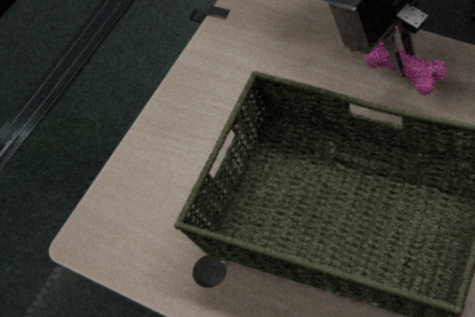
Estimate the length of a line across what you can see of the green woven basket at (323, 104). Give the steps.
Actual size ≈ 26.4 cm
Edge pixels: (312, 286), (370, 101)
Apparent size = √((370 − 312)² + (286 − 101)²) = 194 px
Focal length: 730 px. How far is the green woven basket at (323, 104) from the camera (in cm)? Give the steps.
Distance = focal length × actual size ÷ apparent size = 730 × 26.4 ÷ 194 = 99.3 cm
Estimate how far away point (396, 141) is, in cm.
108.3
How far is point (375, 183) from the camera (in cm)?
106.9
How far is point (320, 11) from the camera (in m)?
1.259
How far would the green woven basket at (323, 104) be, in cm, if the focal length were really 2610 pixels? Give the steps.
Distance = focal length × actual size ÷ apparent size = 2610 × 26.4 ÷ 194 = 355.2 cm
